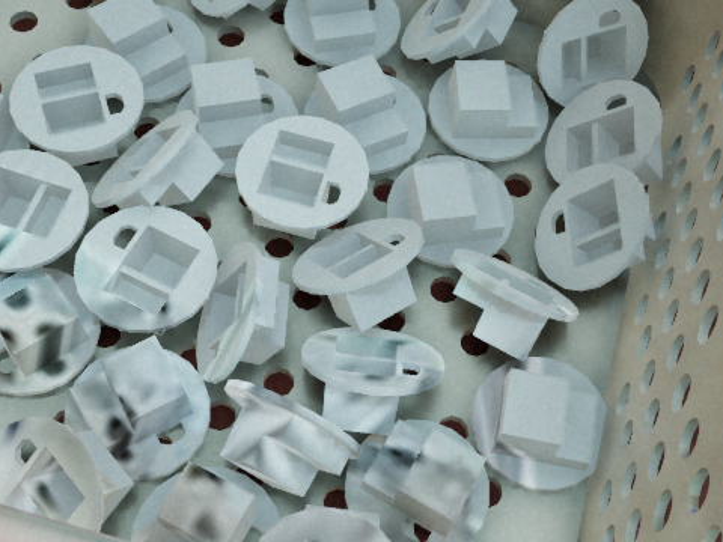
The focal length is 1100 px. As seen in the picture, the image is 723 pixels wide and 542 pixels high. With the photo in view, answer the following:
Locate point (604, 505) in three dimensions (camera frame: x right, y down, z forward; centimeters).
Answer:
(5.4, 5.2, 24.5)

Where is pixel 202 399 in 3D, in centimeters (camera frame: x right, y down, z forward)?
(-3.7, 3.0, 26.0)

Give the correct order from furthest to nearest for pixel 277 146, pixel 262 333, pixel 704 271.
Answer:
pixel 277 146, pixel 262 333, pixel 704 271

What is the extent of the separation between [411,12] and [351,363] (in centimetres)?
11.9

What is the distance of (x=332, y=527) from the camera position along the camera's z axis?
8.97 inches

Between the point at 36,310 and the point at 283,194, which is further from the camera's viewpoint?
the point at 283,194

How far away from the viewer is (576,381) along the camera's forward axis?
10.54 inches

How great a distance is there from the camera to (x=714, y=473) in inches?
7.27

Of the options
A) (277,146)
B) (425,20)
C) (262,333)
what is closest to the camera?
(262,333)

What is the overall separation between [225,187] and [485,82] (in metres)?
0.075

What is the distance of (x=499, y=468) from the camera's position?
0.256 meters

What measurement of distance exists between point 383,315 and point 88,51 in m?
0.105

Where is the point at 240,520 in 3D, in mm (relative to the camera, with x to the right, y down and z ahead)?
(-26, 53, 234)

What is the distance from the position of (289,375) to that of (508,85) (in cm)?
10.0

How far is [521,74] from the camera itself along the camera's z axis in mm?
310

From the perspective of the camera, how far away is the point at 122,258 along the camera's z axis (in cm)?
26.2

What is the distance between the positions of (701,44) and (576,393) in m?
0.103

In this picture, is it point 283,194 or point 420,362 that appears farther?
point 283,194

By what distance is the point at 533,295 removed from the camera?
0.887ft

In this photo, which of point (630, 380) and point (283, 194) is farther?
point (283, 194)

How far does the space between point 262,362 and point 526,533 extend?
74 millimetres

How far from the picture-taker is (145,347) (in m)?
0.251

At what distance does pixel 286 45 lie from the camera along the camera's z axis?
0.315 m
